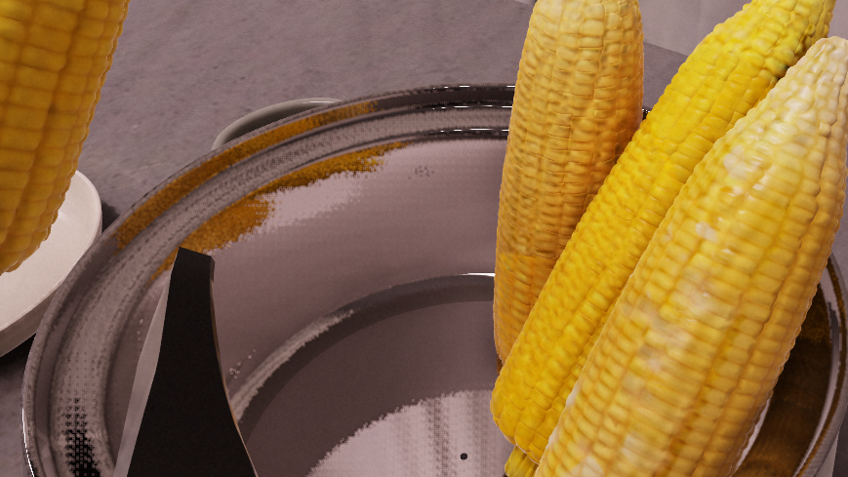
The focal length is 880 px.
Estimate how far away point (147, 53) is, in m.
0.718
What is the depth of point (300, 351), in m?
0.377
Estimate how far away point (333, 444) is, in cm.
33.8
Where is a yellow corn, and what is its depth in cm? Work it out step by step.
Pixel: (748, 289)
Edge pixels: (619, 295), (780, 374)
Span in pixels = sqrt((780 - 619)^2 + (374 - 295)^2) = 179 px
Real span: about 4.8 cm
Distance = focal length * real span / span in pixels = 880 * 4.8 / 179 = 23.6 cm
